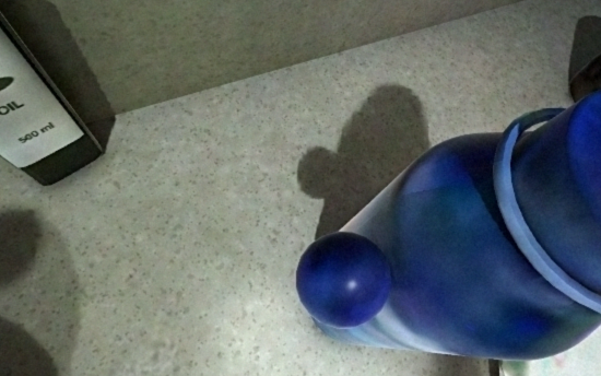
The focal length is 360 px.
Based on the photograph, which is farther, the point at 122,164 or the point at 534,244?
the point at 122,164

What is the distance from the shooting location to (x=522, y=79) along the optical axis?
0.483 metres

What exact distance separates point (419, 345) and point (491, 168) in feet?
0.333

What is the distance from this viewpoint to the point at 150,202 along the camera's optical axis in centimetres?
33.5

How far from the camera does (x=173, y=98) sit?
0.378 m

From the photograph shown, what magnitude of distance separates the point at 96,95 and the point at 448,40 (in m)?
0.436

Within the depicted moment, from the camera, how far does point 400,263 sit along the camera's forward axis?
14.2cm

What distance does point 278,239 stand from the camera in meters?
0.342

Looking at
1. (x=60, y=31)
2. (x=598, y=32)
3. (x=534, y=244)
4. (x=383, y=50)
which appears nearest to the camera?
(x=534, y=244)

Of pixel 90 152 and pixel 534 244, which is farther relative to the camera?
pixel 90 152

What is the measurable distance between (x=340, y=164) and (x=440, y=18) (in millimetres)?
274

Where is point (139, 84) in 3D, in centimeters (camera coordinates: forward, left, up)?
(33.8, 14.9, 9.6)

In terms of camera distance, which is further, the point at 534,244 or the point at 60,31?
the point at 60,31

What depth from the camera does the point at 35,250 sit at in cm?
30.6

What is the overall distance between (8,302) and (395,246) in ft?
1.015

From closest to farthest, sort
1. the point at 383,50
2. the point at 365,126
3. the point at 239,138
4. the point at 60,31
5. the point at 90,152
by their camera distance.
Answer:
the point at 60,31
the point at 90,152
the point at 239,138
the point at 365,126
the point at 383,50

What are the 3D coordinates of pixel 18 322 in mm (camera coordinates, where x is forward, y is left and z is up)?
(286, 216, -104)

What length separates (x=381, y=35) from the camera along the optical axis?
451 millimetres

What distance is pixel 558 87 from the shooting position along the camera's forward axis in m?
0.489

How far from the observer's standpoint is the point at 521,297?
112mm

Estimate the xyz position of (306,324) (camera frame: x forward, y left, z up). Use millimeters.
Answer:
(319, -6, -122)

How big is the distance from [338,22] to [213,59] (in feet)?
0.468

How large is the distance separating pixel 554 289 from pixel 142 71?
338 mm
